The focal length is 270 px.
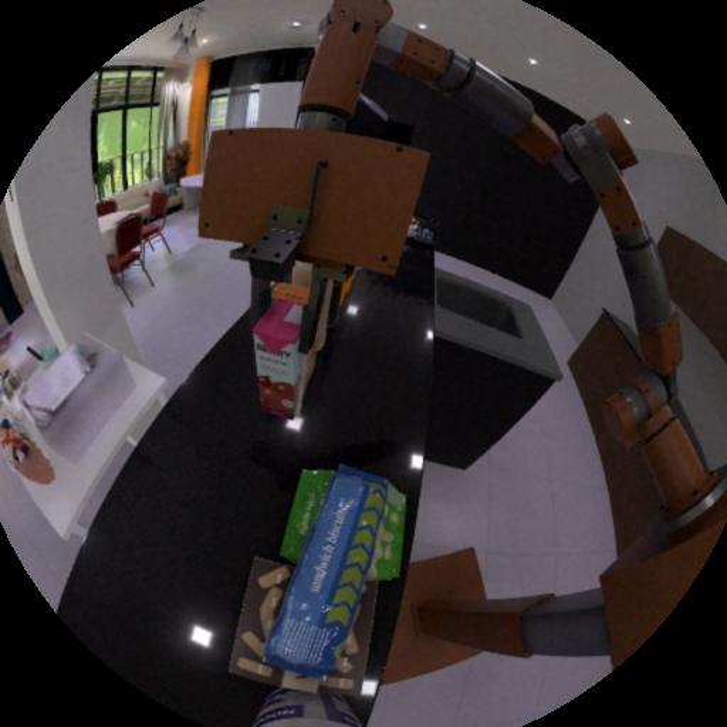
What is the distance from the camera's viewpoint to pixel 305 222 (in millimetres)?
159

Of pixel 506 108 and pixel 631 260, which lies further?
pixel 631 260

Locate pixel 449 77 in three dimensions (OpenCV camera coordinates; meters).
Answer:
(0.078, -0.258, 0.139)

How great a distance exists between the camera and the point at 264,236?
0.506ft

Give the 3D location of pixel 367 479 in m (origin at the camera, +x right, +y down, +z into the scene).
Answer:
(0.003, 0.098, 0.217)

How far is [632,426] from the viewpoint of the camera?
0.260 meters

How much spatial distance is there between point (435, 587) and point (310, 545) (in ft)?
3.774

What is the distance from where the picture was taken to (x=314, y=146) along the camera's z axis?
0.133 metres

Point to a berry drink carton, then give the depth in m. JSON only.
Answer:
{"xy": [277, 344], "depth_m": 0.210}

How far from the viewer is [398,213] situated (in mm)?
152

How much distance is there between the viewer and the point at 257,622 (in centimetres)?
12.7

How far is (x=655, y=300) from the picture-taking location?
0.205 m

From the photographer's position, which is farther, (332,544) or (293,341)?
(293,341)

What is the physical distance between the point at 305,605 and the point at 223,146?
0.315 m

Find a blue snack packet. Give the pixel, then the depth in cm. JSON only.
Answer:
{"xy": [325, 574], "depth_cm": 14.2}

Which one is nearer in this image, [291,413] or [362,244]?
[362,244]

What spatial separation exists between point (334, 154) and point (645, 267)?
0.383 m

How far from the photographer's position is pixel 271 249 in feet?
0.495

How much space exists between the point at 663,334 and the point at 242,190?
51.3 cm
